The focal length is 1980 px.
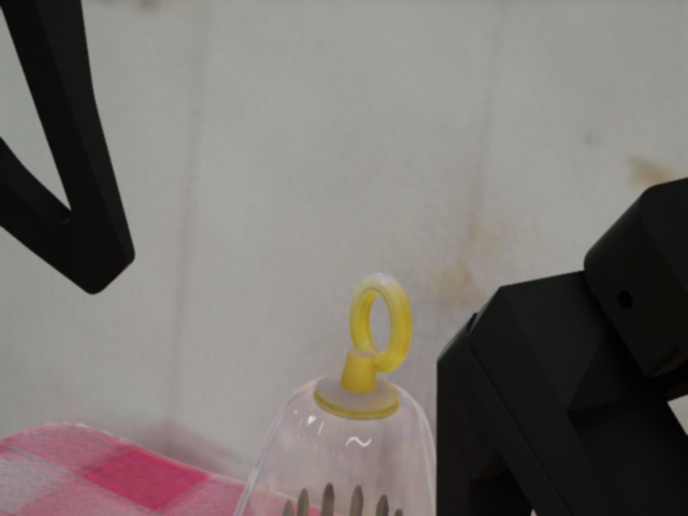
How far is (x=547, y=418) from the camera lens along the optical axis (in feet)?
0.806

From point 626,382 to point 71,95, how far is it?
168 mm

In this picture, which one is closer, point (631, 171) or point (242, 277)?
point (631, 171)

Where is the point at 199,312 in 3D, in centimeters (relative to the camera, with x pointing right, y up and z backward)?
(-4.6, -1.7, -63.0)

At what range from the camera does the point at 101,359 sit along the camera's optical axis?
66.4 centimetres

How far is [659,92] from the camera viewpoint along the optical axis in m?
0.508

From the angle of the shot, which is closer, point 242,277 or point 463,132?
point 463,132

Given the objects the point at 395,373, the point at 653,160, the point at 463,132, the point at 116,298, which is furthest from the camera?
the point at 116,298

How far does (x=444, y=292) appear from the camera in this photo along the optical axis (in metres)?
0.568

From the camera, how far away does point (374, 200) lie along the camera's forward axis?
1.885 feet

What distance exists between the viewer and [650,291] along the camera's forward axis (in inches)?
9.48

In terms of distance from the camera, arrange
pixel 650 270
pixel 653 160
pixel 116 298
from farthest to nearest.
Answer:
pixel 116 298
pixel 653 160
pixel 650 270

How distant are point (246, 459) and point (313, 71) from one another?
13.5cm

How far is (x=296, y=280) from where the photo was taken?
0.602 meters

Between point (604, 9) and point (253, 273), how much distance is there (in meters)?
0.155

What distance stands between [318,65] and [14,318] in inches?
6.82

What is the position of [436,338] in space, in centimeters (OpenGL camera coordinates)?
(2.7, -2.3, -57.5)

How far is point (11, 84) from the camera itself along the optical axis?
2.147 feet

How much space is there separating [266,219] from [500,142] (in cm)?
9.2

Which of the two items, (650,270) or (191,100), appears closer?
(650,270)

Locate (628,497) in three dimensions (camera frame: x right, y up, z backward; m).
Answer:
(0.035, -0.030, -0.244)

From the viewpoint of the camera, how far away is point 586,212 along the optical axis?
531mm
